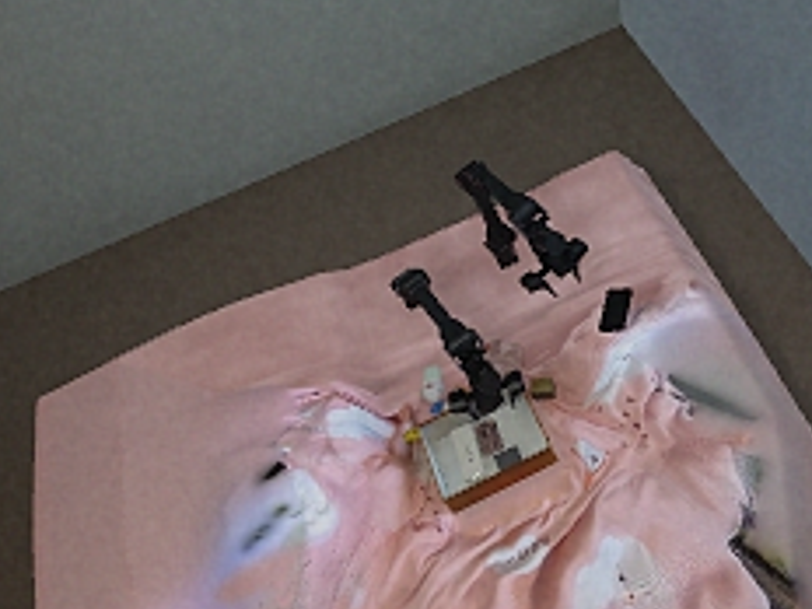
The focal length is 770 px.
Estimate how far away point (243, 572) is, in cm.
177.1
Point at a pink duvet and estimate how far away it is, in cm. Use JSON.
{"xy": [652, 260], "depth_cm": 217.5}
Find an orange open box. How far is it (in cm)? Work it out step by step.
Location: (442, 453)
Edge pixels: (430, 472), (538, 418)
Size in pixels = sqrt((538 - 430)^2 + (472 - 418)^2) = 121 px
Physical size ≈ 30.8 cm
Distance from the camera = focal length * physical size / size in pixels = 770 * 30.8 / 121 = 196.0 cm
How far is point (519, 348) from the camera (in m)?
2.096
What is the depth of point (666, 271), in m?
2.142
